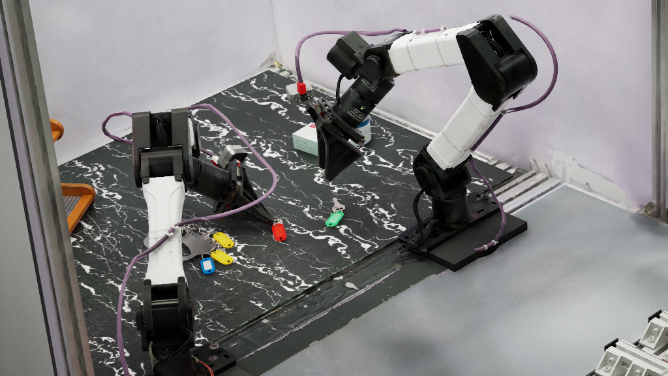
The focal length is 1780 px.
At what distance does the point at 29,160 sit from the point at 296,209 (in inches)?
44.89

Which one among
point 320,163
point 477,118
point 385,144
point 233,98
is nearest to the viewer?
point 477,118

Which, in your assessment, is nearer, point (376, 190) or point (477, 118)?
point (477, 118)

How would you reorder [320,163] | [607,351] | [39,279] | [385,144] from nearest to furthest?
[39,279] < [607,351] < [320,163] < [385,144]

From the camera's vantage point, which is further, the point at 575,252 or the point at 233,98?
the point at 233,98

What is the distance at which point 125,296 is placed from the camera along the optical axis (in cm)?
301.1

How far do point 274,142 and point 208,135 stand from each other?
14.1 centimetres

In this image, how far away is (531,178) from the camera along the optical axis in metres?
3.252

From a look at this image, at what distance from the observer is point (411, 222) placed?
314.2 centimetres

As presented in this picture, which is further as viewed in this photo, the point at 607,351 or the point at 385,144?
the point at 385,144

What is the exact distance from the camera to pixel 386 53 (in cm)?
297.3

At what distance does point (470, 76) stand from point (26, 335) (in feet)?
3.020

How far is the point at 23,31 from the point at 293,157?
1.384 metres

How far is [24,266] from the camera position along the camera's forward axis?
2.184m

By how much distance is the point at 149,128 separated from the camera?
9.352ft

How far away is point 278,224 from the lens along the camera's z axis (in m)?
3.156

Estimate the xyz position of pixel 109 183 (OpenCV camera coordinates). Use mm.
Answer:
(-426, -9, 3365)

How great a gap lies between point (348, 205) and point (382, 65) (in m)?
0.333

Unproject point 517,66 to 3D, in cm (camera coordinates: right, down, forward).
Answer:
(29.3, -19.4, 283.1)

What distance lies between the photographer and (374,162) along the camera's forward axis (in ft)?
10.976

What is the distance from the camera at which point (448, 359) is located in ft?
9.103

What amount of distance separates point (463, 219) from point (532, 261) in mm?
149

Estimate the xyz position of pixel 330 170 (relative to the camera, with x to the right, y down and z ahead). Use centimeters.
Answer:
(-0.6, -3.1, 310.3)
